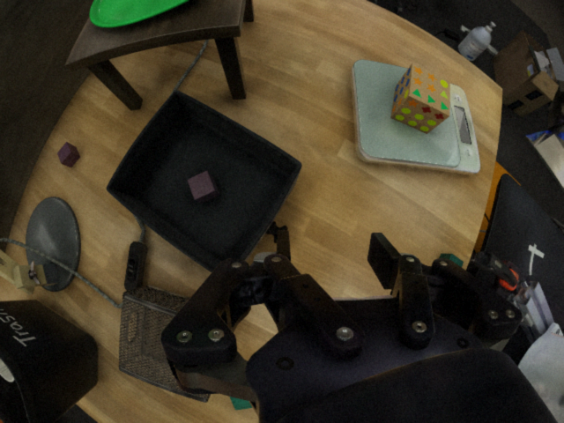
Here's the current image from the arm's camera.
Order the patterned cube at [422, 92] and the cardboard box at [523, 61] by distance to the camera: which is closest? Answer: the patterned cube
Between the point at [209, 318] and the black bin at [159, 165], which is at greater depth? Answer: the black bin at [159, 165]
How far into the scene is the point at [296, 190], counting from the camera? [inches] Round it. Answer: 12 in
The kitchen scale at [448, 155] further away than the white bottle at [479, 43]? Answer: no
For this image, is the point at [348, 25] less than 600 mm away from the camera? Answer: yes
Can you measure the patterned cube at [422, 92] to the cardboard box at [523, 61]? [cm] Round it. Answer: 166 cm
